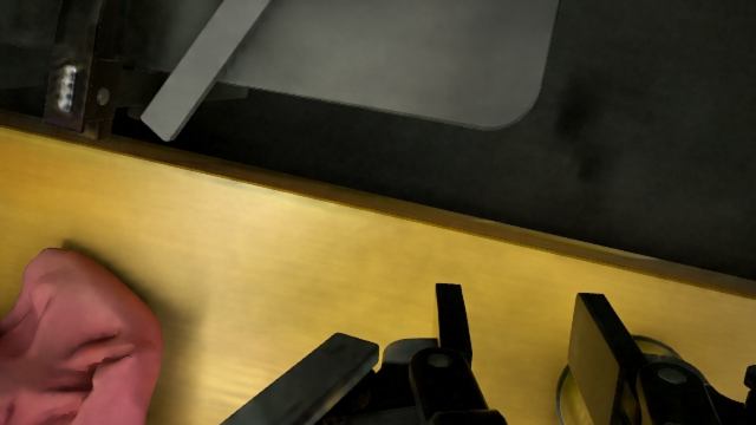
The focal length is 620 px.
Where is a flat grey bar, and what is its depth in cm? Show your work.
Pixel: (187, 83)
Endpoints: (189, 48), (222, 73)
Apparent span = √((222 - 189)² + (73 - 48)²) = 41 px
Real span ≈ 1.7 cm
Depth = focal length × real span / apparent span = 620 × 1.7 / 41 = 25.7 cm
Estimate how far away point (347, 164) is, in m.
1.027
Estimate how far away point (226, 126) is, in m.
1.028
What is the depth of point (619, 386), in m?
0.131
